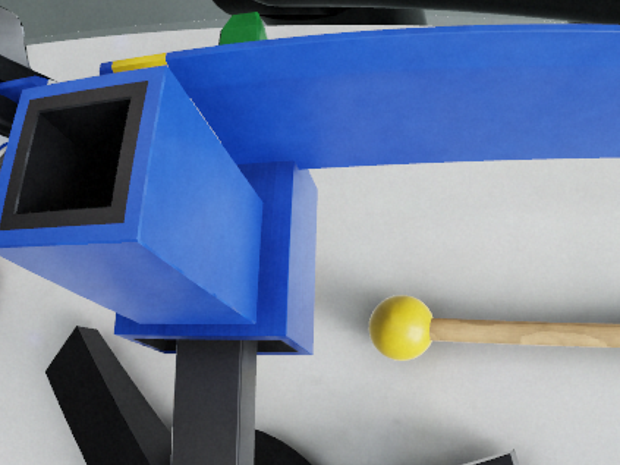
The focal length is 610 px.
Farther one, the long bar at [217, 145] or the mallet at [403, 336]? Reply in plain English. Of the long bar at [217, 145] and the mallet at [403, 336], the camera is farther from the mallet.
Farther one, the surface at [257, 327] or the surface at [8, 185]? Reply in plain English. Of the surface at [257, 327] and the surface at [8, 185], the camera is farther from the surface at [257, 327].
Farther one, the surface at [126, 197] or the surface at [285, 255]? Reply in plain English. Of the surface at [126, 197] and the surface at [285, 255], the camera is farther from the surface at [285, 255].
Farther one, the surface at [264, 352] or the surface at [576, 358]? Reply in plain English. Of the surface at [264, 352] and the surface at [576, 358], the camera is farther from the surface at [576, 358].
